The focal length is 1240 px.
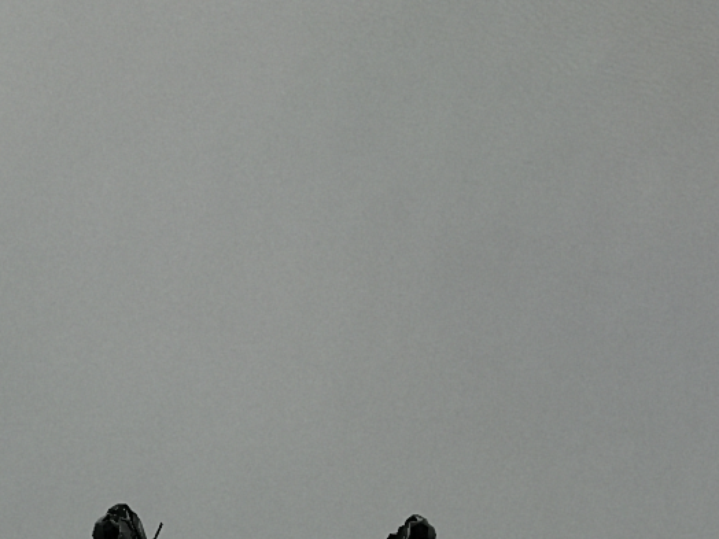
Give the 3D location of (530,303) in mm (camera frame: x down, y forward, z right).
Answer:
(8, 316, 42)

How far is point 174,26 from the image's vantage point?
32.7 centimetres

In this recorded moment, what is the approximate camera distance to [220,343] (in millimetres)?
307

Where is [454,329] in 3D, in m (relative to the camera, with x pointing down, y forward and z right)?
(0.015, 0.313, 0.023)

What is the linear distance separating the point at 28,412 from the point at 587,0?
0.182 meters

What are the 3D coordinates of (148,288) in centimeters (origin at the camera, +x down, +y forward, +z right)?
(0.5, 30.9, -5.3)

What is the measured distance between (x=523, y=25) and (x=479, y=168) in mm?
43

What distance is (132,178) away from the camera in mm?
316

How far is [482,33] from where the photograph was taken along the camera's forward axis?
0.333m

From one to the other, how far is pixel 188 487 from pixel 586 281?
0.365 ft

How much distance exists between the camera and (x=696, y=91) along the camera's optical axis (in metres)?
0.333

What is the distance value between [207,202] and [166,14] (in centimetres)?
5.4

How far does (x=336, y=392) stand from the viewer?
307 millimetres

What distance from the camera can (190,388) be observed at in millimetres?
304

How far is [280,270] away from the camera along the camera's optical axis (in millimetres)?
313

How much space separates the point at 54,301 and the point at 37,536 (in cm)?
5.7

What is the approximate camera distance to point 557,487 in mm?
305
